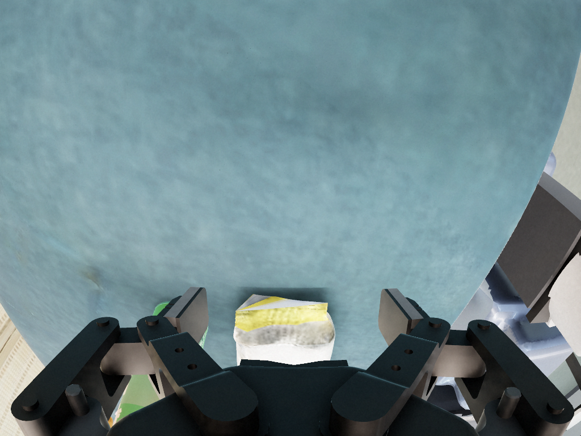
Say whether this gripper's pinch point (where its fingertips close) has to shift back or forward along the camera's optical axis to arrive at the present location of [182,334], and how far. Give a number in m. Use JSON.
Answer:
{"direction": "back", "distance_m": 0.066}

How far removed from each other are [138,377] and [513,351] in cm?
27.5

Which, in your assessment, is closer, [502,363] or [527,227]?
[502,363]

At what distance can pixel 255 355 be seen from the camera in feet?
0.884

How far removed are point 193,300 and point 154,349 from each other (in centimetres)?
4.9

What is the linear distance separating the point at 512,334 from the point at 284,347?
38.2 centimetres

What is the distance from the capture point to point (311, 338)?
10.59 inches

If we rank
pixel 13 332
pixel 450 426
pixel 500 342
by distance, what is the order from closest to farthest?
pixel 450 426 → pixel 500 342 → pixel 13 332

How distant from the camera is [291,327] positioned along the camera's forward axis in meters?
0.276

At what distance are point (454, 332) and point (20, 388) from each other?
0.902 m

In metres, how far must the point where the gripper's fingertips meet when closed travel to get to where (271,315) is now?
0.149

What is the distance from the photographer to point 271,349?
26.8cm

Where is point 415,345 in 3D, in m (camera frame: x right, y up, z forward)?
(0.035, -0.036, 0.074)

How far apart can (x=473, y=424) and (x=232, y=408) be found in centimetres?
76.8

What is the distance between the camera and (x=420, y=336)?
0.088 m

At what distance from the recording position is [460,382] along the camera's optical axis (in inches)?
3.43

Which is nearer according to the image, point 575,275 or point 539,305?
point 575,275

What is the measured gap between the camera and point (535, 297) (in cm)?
30.0

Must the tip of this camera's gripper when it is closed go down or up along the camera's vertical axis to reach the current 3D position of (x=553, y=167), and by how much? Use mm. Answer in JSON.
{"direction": "up", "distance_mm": 191}

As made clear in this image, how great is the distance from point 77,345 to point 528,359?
0.139m

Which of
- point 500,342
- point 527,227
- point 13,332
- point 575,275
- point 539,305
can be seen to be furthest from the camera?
point 13,332

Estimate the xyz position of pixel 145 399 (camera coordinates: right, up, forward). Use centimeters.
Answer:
(-12.3, -15.3, 20.2)

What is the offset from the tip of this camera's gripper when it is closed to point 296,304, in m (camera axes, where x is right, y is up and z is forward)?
(0.004, -0.037, 0.124)

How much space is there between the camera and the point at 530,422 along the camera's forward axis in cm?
4.3

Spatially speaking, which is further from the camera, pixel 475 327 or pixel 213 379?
pixel 475 327

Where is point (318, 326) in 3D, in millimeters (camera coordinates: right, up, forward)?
(27, -103, 273)

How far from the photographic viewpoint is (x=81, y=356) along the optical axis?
6.8 cm
